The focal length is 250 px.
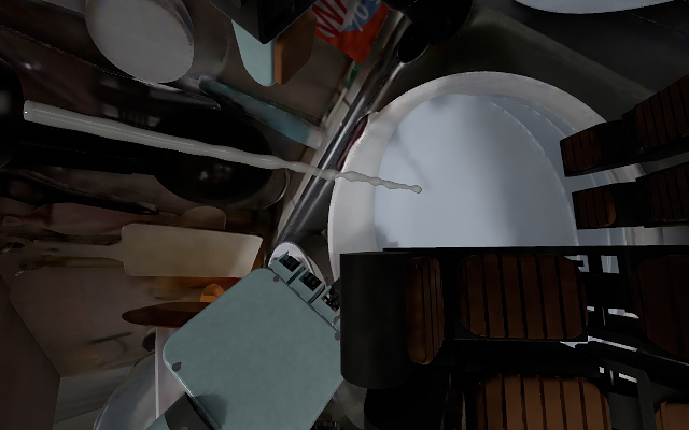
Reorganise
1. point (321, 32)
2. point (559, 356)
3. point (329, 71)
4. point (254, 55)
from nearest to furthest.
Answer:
point (559, 356), point (254, 55), point (321, 32), point (329, 71)

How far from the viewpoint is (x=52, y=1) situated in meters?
0.20

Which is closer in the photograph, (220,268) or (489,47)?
(489,47)

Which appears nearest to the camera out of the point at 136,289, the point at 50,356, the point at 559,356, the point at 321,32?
the point at 559,356

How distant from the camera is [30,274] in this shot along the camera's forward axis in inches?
15.76

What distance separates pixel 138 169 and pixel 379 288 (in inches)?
15.95

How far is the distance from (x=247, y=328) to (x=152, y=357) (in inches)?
26.20

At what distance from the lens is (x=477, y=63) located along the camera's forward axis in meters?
0.28

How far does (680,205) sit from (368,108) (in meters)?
0.27

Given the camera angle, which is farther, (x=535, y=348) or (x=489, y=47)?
(x=489, y=47)

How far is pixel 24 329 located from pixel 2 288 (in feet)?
0.57

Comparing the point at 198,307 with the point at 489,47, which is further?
the point at 198,307

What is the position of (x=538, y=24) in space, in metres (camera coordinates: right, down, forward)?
(0.137, -0.134, 0.175)

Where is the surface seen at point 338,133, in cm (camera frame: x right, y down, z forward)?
(-0.8, -11.5, 35.4)

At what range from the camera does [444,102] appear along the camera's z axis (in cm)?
19.7

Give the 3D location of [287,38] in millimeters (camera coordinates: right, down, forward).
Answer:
(-17, -52, 73)

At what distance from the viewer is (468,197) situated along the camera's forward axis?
0.670ft

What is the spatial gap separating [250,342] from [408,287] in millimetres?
173

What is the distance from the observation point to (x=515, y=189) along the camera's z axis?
0.15 meters

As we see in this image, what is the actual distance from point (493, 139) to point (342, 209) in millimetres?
205

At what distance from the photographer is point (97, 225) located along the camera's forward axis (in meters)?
0.37

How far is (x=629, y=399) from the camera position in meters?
0.05

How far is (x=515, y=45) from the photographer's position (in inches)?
8.73
